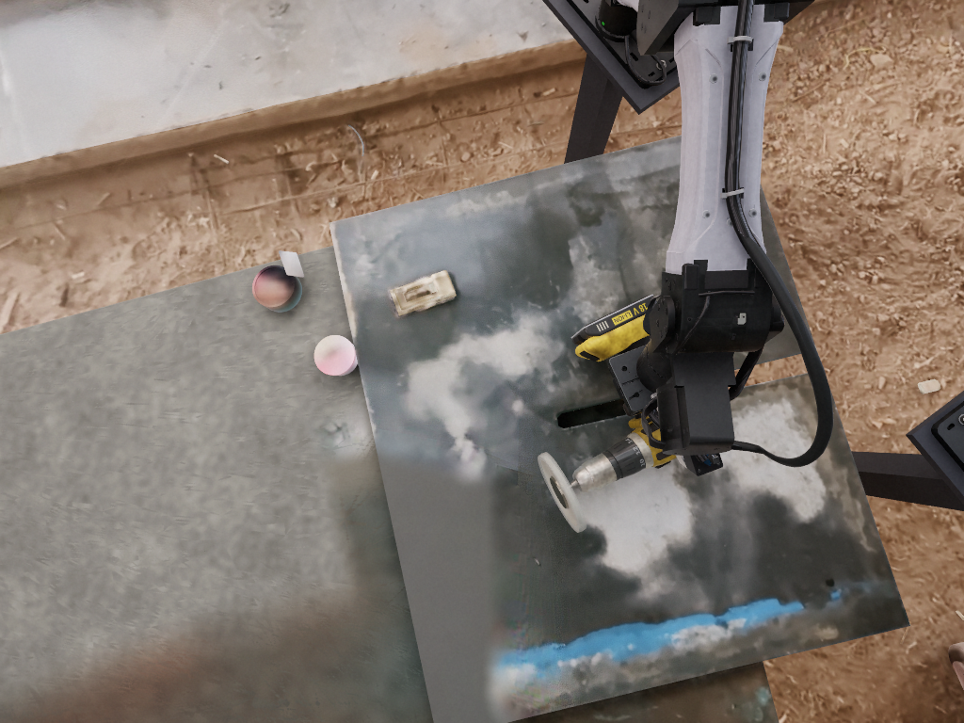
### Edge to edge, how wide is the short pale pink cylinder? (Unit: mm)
55 mm

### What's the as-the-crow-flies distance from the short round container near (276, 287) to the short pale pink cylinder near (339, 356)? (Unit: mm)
131 mm

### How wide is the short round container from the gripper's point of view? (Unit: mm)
74 mm

